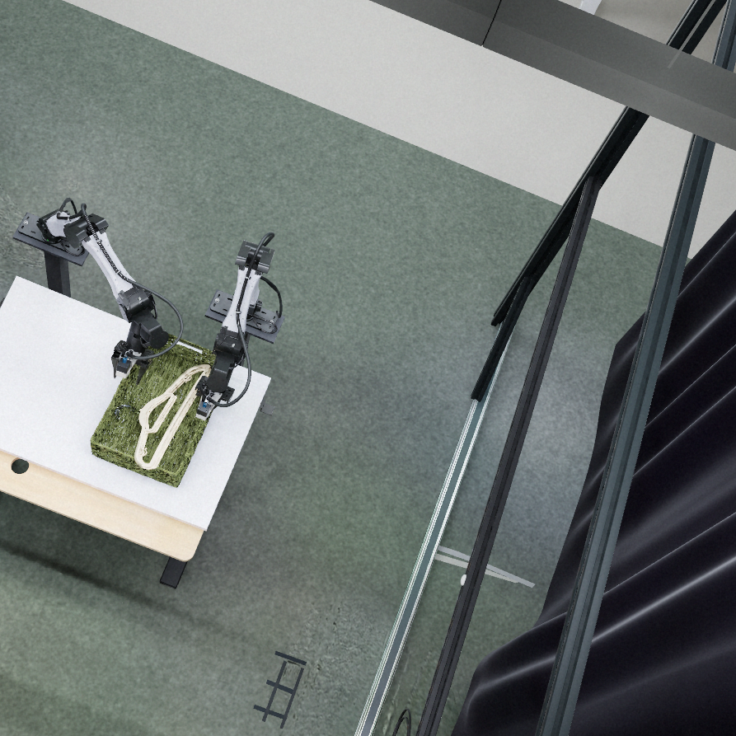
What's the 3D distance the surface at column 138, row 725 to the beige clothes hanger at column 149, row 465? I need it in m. 1.00 m
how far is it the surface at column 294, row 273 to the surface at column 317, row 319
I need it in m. 0.20 m
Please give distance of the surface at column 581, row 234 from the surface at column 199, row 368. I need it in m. 1.18 m
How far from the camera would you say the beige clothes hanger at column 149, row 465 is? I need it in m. 3.25 m
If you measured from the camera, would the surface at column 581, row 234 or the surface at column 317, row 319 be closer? the surface at column 581, row 234
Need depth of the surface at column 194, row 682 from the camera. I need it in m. 3.85 m
